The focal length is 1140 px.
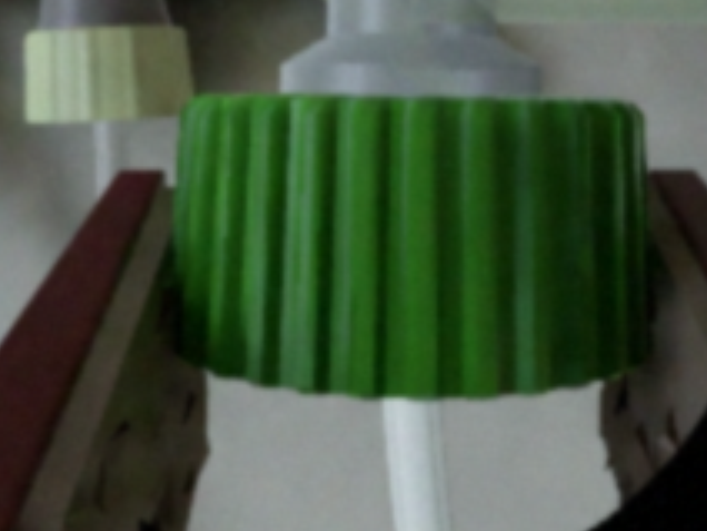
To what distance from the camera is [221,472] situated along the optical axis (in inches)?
9.53

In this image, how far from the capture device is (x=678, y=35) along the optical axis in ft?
0.68

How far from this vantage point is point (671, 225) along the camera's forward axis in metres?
0.08

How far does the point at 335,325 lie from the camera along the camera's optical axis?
0.215ft

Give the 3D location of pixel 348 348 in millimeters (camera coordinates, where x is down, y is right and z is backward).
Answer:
(5, 0, -66)

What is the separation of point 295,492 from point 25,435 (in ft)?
0.62

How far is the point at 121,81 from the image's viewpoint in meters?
0.19

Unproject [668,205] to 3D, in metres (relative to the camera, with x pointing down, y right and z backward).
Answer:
(-0.004, 0.022, -0.080)

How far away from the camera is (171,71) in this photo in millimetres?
196

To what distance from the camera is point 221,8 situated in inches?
8.45

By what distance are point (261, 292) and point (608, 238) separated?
0.02 m

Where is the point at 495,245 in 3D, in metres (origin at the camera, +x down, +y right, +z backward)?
(-0.001, 0.008, -0.064)

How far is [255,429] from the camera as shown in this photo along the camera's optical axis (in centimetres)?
23.8

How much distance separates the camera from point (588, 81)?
0.693 feet
